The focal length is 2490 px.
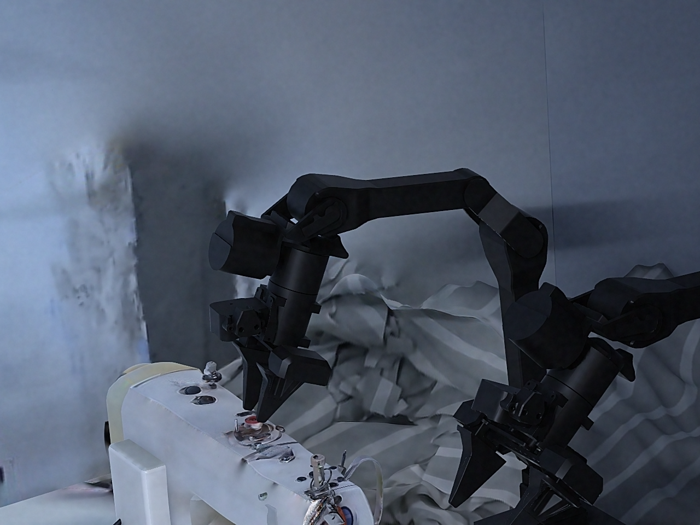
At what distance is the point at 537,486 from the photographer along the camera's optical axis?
7.803ft

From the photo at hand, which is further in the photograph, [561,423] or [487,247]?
[487,247]

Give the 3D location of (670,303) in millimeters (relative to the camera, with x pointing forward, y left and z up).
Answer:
(2453, -316, -41)

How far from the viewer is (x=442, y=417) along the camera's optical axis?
3427mm

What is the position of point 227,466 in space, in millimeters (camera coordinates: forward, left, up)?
(2779, 136, -228)

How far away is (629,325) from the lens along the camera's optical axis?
241.3 centimetres

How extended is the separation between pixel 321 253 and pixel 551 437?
1.464 ft

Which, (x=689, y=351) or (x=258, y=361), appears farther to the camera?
(x=689, y=351)

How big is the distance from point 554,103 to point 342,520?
1.136m

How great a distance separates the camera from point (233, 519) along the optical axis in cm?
278.1

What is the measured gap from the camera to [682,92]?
3.724m

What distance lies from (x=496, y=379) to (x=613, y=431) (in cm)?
18.1

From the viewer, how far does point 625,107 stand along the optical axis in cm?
367.6

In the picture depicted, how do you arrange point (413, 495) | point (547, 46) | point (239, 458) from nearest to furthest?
point (239, 458) < point (413, 495) < point (547, 46)

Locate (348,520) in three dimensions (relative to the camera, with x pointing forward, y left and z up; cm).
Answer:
(267.1, 0.1, -27.6)

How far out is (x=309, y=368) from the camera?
2.719m

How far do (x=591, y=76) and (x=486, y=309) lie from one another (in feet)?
1.240

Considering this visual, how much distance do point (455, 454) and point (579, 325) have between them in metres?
0.961

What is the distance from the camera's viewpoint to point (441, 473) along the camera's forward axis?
3.331 metres

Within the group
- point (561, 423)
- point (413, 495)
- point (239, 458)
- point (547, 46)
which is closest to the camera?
point (561, 423)

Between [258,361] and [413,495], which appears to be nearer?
[258,361]

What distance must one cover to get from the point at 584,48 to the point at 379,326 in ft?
1.707

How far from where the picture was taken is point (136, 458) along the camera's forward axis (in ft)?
9.624
